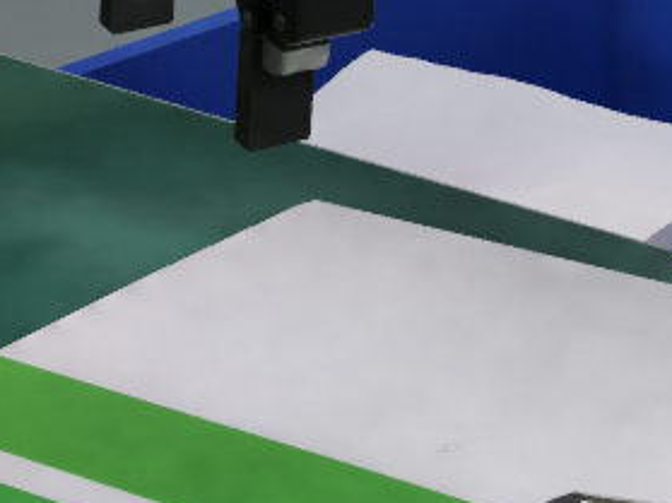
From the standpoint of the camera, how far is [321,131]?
7.062 ft

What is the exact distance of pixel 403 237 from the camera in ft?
4.866

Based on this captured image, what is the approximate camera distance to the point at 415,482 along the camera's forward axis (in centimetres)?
128.9

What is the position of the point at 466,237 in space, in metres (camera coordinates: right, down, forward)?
(0.049, -0.005, 1.478)

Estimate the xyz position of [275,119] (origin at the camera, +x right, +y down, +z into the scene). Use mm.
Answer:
(-18, -39, 1156)

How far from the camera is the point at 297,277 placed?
1.456m

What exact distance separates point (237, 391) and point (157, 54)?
0.935 metres

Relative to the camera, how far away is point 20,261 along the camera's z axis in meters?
1.506

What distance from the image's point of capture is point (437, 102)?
7.156ft

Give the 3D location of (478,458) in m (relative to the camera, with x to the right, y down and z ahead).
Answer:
(0.047, 0.069, 1.302)

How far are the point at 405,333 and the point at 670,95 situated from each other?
44.09 inches

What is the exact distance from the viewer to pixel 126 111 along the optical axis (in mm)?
1647

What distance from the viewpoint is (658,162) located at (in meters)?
2.071

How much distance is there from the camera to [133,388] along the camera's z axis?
1.376m
